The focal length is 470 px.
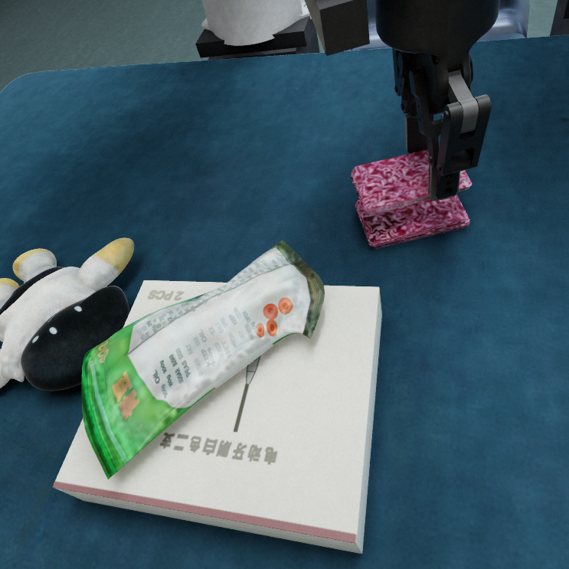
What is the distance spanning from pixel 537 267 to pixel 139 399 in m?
0.32

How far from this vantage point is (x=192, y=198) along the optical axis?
523mm

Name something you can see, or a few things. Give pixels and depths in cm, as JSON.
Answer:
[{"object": "pink marbled block", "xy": [392, 175], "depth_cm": 40.4}]

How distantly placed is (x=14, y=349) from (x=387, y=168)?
352 millimetres

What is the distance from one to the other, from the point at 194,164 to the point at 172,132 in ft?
0.28

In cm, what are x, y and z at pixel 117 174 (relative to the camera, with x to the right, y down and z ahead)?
(-20.7, -13.7, 58.4)

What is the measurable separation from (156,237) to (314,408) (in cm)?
27.8

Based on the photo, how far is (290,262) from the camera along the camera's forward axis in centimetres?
36.4

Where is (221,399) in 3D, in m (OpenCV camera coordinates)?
(-0.043, 0.079, 0.323)

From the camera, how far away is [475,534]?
278 millimetres

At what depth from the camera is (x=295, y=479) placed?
11.07 inches

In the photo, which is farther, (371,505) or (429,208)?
(429,208)

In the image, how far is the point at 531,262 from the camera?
38.0 centimetres

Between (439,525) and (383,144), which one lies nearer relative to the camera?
(439,525)

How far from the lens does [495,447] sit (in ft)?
1.00

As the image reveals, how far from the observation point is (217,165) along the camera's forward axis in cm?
55.1

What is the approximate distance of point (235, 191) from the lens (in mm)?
515

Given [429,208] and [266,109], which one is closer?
[429,208]
